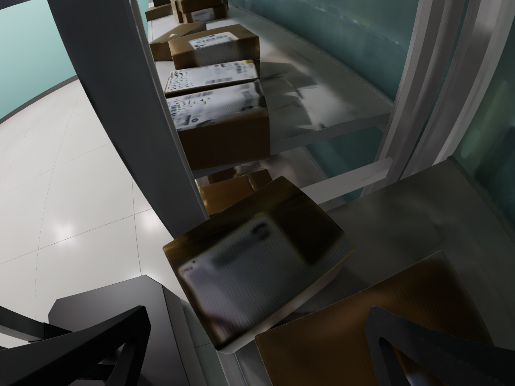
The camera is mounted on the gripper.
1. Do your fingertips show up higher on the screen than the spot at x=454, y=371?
Yes.
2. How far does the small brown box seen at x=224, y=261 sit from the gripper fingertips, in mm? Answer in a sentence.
The gap between the jaw tips and the small brown box seen at x=224, y=261 is about 72 mm.
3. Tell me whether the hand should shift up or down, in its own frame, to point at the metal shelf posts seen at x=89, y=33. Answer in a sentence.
For pointing at the metal shelf posts seen at x=89, y=33, the required vertical shift in the tool frame is up.
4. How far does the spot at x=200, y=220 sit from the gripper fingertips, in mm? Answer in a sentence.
The gap between the jaw tips and the spot at x=200, y=220 is about 119 mm.
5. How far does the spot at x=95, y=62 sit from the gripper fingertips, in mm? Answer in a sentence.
The gap between the jaw tips and the spot at x=95, y=62 is about 135 mm.
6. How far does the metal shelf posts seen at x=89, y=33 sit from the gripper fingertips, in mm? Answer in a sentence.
The gap between the jaw tips and the metal shelf posts seen at x=89, y=33 is about 143 mm.
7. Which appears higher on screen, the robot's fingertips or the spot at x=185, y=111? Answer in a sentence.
The spot at x=185, y=111 is higher in the picture.
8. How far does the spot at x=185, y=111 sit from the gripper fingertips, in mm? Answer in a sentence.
The gap between the jaw tips and the spot at x=185, y=111 is about 250 mm.
